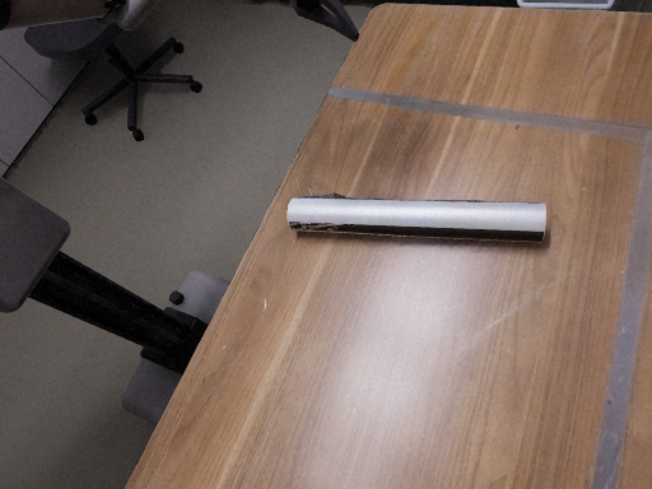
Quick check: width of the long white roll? About 1.8 inches
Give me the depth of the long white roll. About 21.3 inches
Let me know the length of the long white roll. About 12.2 inches
